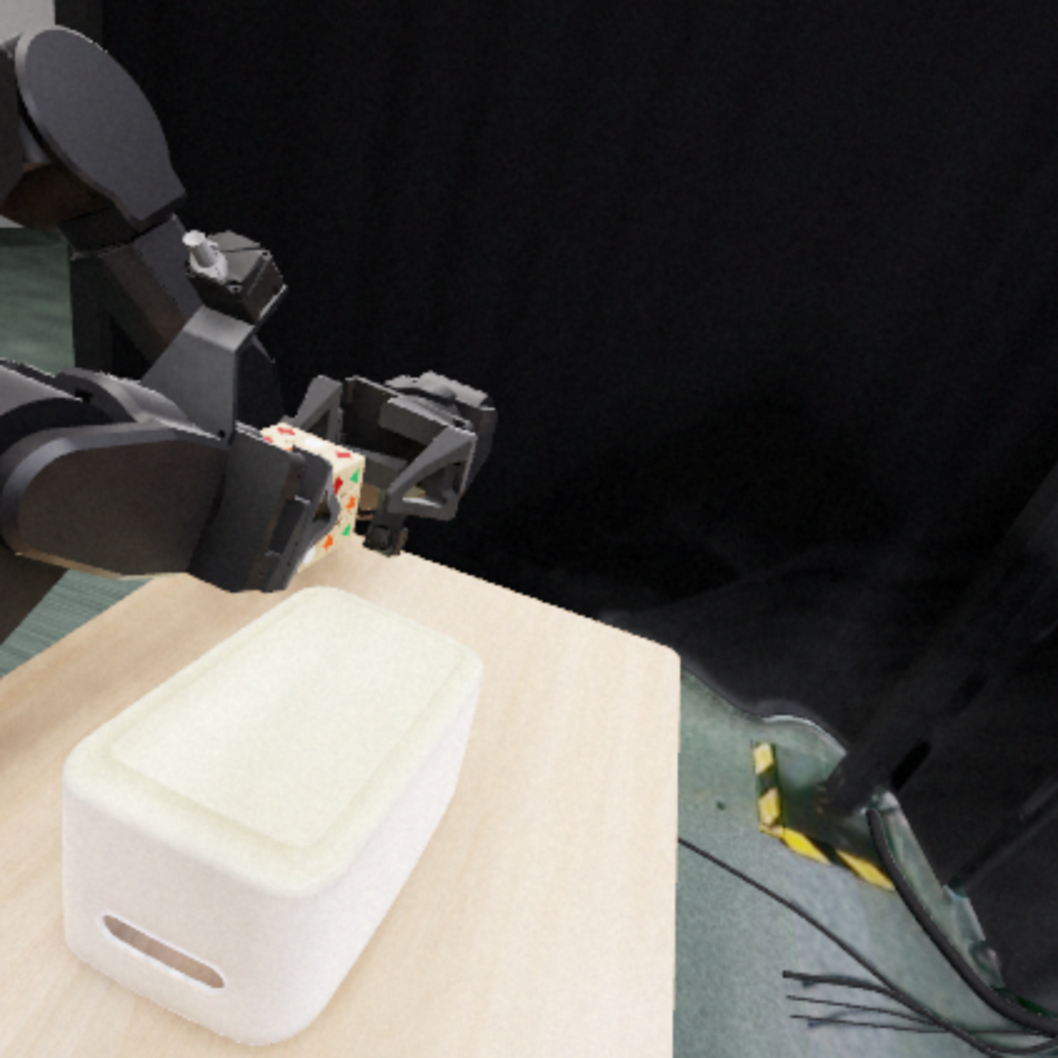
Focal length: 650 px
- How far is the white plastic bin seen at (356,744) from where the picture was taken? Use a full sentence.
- The photo places the white plastic bin seen at (356,744) at a depth of 0.412 metres.
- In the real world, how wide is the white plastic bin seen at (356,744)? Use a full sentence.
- The true width of the white plastic bin seen at (356,744) is 0.220 metres.
